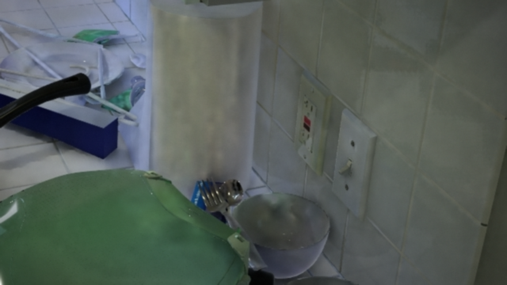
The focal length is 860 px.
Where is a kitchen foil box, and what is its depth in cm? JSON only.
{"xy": [51, 123], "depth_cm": 130.3}
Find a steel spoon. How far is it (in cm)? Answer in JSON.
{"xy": [226, 191], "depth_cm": 113.0}
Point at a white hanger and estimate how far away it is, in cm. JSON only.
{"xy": [74, 39], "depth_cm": 162.5}
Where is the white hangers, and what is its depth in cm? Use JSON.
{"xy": [91, 94], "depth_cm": 140.3}
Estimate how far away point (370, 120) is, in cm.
96.1
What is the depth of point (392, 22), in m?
0.89
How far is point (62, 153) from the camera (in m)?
1.30
